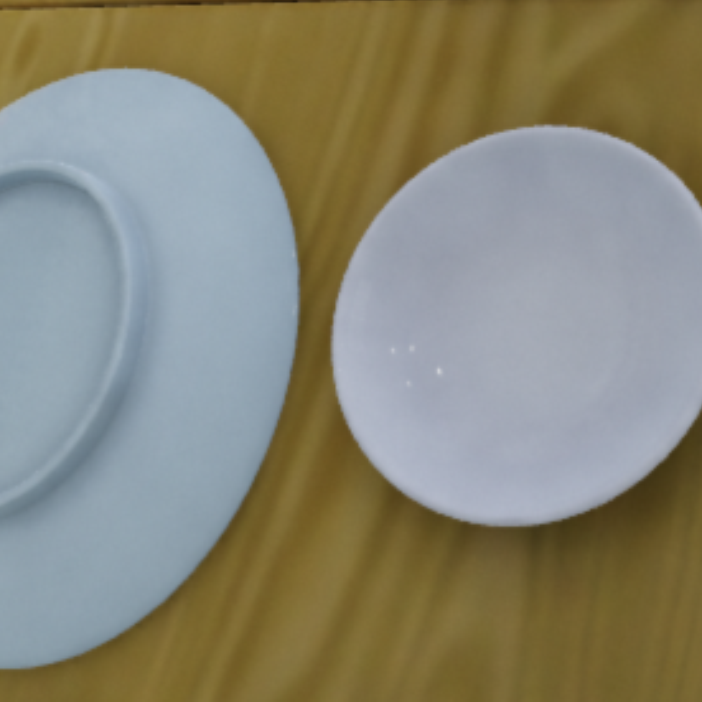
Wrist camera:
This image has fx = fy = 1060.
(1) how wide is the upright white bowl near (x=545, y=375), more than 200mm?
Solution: no
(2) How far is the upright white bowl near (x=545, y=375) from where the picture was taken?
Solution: 256mm
